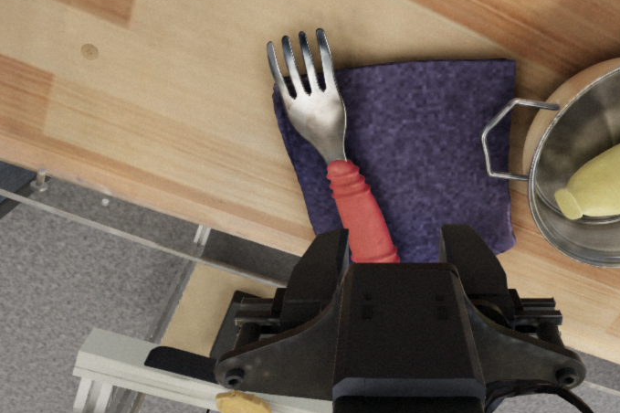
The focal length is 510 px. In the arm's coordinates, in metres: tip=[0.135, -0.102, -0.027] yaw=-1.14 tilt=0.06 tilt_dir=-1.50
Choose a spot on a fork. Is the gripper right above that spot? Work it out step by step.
Fork: pixel (369, 232)
Spot straight below the gripper: (384, 195)
Offset right in the picture ≈ -0.008 m
Offset up in the picture ≈ -0.015 m
Picture right, in the arm's axes = (cos(yaw), sin(yaw)) = (cos(-1.14), sin(-1.14)) = (0.418, -0.909)
Picture up, in the arm's axes = (-sin(yaw), cos(yaw)) = (0.909, 0.418)
Move = offset right × picture right + offset up × picture up = -0.008 × (0.418, -0.909) + (-0.015) × (0.909, 0.418) = (-0.017, 0.001) m
Target = tip + move = (0.135, -0.102) + (-0.017, 0.001) = (0.118, -0.101) m
Length of the move = √((-0.017)² + 0.001²) = 0.017 m
Lined up (within 0.02 m)? 0.017 < 0.02, so yes
